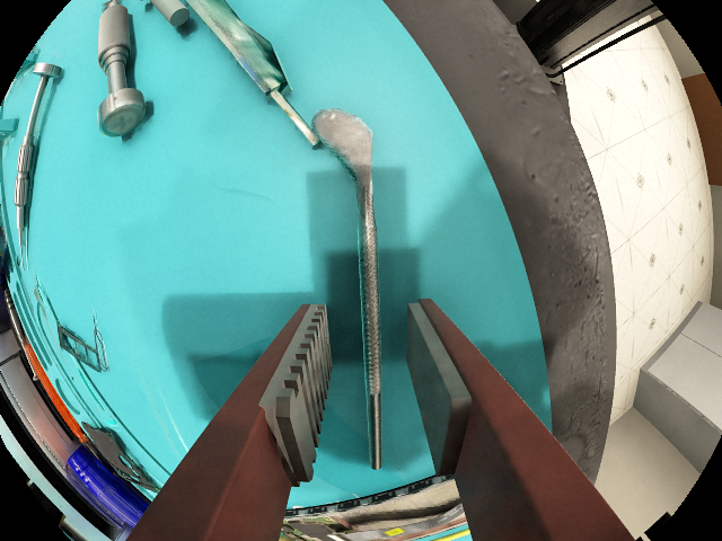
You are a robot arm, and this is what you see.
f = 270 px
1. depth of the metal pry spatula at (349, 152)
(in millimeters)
70
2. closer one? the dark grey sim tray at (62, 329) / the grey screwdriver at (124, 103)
grey screwdriver
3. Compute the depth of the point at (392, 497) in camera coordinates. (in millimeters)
101
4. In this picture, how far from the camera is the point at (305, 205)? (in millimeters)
76
